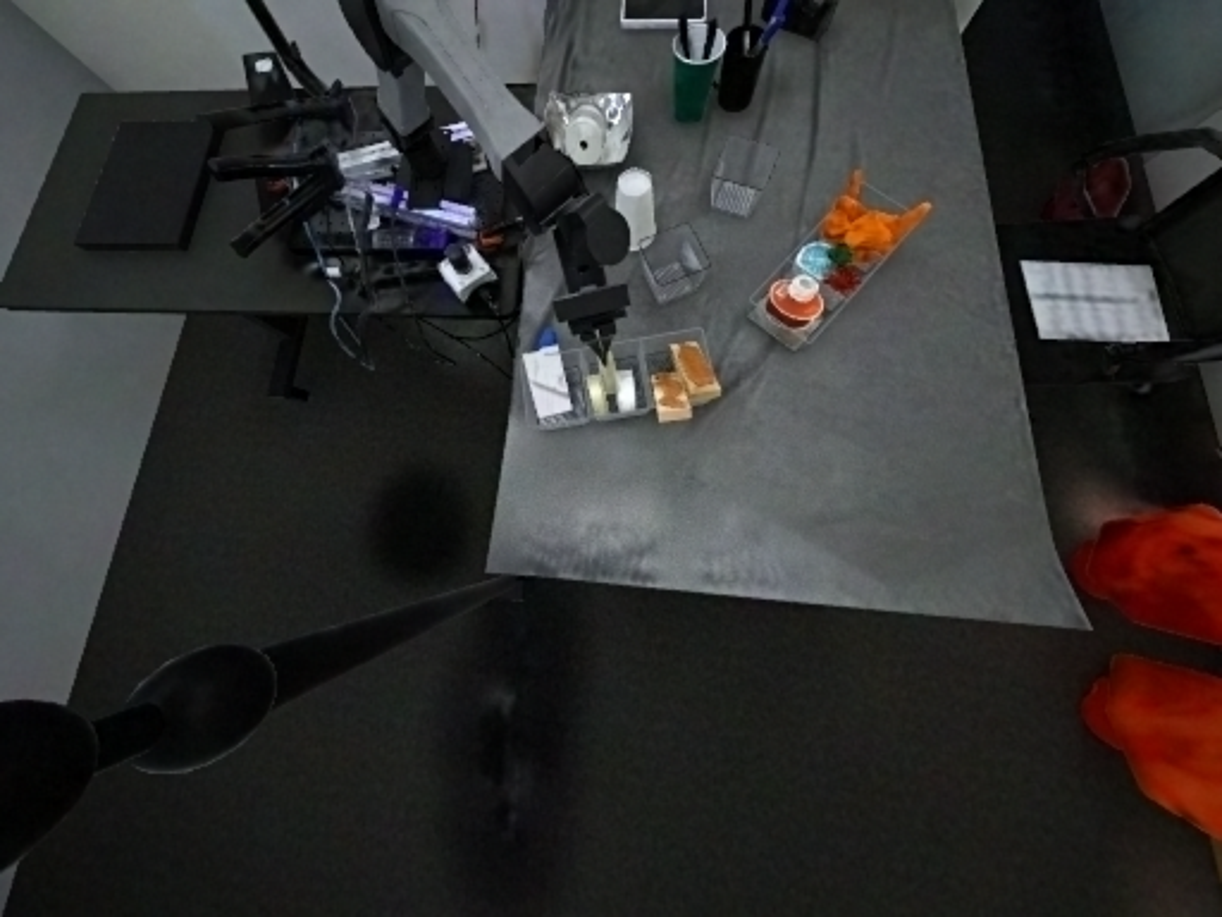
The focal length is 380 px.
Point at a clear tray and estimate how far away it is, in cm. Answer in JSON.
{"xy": [655, 259], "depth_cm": 73.4}
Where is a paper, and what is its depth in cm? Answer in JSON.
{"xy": [1056, 287], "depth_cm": 98.8}
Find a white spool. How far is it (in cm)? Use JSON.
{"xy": [583, 144], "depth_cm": 79.1}
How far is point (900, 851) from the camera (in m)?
1.142
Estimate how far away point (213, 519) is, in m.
1.469
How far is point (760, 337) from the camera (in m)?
0.720
